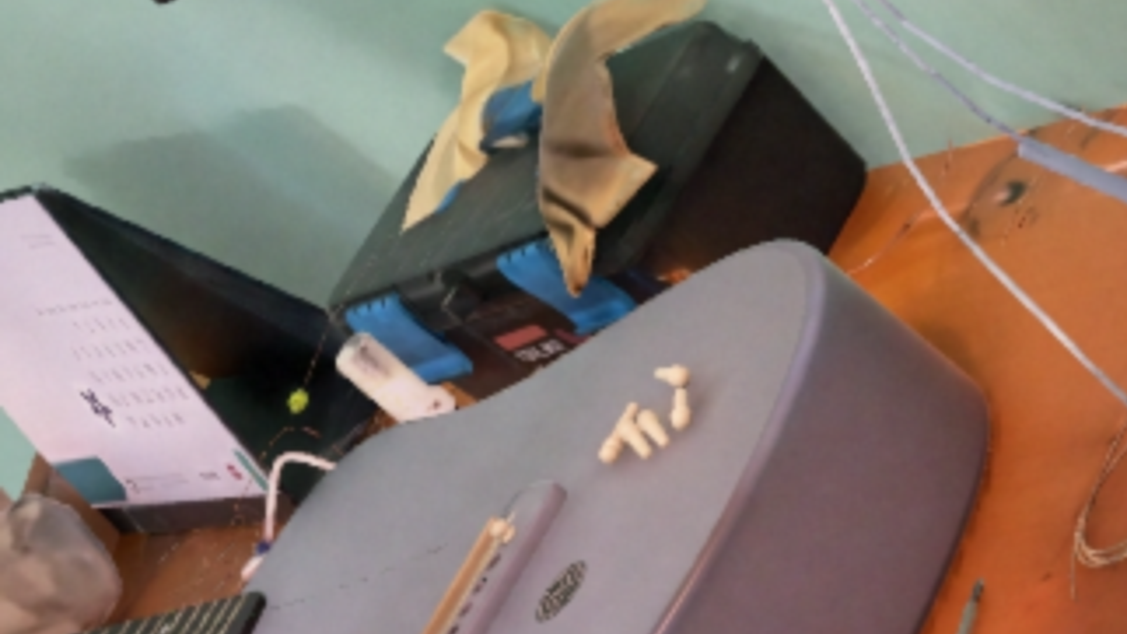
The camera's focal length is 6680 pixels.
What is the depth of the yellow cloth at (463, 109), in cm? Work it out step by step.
Physical size ≈ 9.2 cm
Endpoints: (409, 202), (517, 17)
Size in the image = √((517 − 409)² + (202 − 17)²) = 214 px
Depth = focal length × physical size ÷ size in the image = 6680 × 9.2 ÷ 214 = 287.2 cm
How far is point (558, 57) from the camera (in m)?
2.71
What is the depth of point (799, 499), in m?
2.35
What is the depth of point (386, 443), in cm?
266.6
